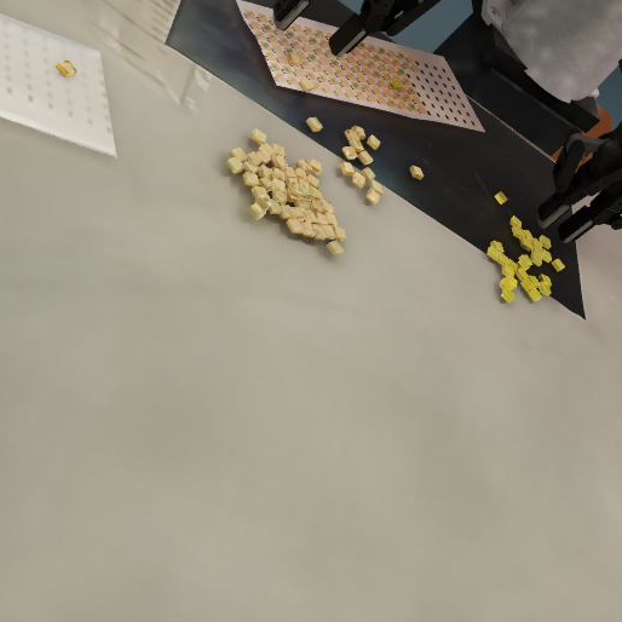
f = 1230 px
When the point at column 617, row 55 and the point at column 5, row 21 are compared by camera distance, the farther is the point at column 617, row 55.
The scene depth at the point at column 304, row 217 is 94 centimeters.
From where the picture was taken, the point at column 266, row 177 is about 94 centimeters away.
Between the point at column 328, row 238 and the point at column 7, row 114, the one closer to the camera is the point at column 7, row 114.
